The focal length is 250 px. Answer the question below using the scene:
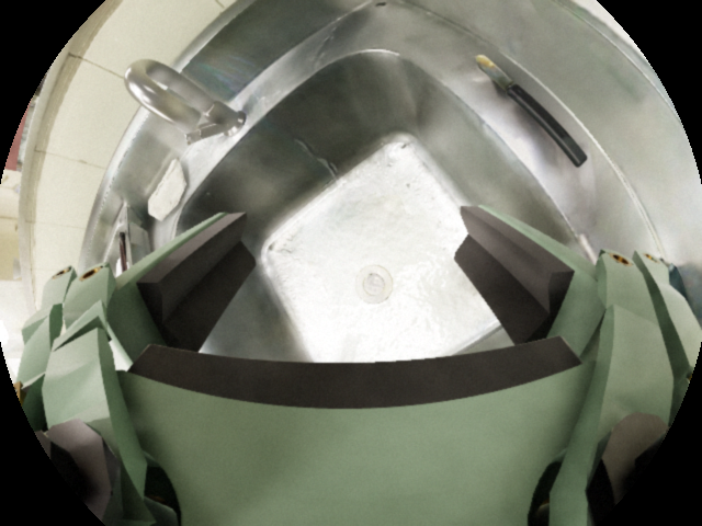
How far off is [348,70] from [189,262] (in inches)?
15.54

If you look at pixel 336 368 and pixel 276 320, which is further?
pixel 276 320

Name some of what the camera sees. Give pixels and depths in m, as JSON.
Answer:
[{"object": "black handled knife", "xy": [578, 160], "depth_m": 0.161}, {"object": "silver sink tap spout", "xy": [144, 87], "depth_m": 0.127}]

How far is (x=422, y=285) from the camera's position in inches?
19.24

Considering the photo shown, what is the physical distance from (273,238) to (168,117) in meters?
0.451

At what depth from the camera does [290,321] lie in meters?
0.568

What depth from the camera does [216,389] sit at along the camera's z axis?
1.9 cm

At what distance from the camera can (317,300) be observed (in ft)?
1.853

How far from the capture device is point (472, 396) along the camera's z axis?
0.056 feet

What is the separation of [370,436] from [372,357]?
0.535 meters

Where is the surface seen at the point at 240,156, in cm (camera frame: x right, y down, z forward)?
(-18.4, -17.8, 35.9)

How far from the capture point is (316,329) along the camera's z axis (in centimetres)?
55.8

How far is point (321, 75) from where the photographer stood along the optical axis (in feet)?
0.970

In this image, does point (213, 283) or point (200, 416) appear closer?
point (200, 416)

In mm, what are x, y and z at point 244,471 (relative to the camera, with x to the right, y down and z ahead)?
(-7, 15, 12)

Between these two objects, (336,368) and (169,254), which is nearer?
(336,368)

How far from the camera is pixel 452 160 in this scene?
1.227ft

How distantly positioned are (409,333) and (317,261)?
0.863 feet
